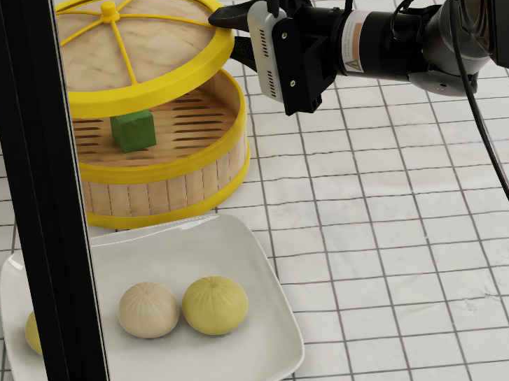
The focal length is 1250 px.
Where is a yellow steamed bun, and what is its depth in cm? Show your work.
Pixel: (206, 297)
Endpoints: (182, 305), (248, 305)
Size in the image = 248 - 182 = 66 px
True size ≈ 5.6 cm
Distance from the camera = focal length * true size / size in the image = 1250 * 5.6 / 66 = 106.1 cm
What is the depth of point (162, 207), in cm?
116.1
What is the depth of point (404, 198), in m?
1.199
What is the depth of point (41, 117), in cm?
54.0
